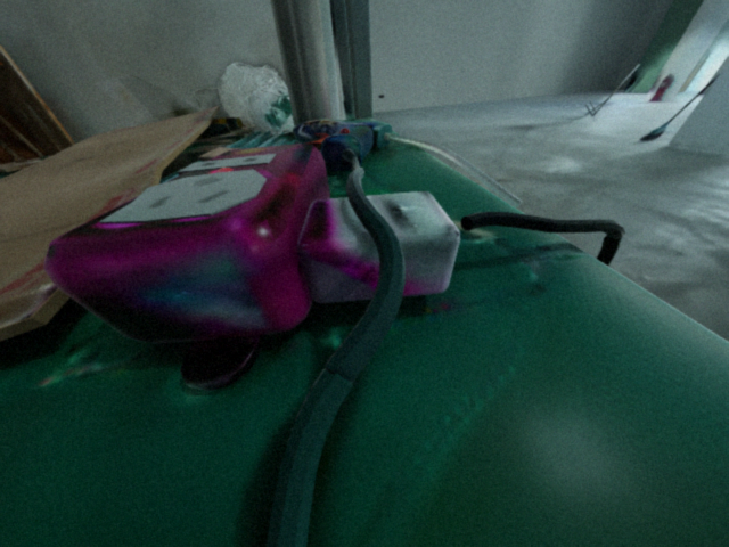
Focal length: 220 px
The blue orange glue gun at (344,147) lies at roughly 18 centimeters from the camera.
A straight line from the spot at pixel (0,356) to the purple power strip at (178,278) would be 9 centimeters long.
From the lens, the spot at pixel (305,14) is about 23 centimeters away.
Of the spot at pixel (0,356) and the purple power strip at (178,278), the lower depth value goes to the purple power strip at (178,278).
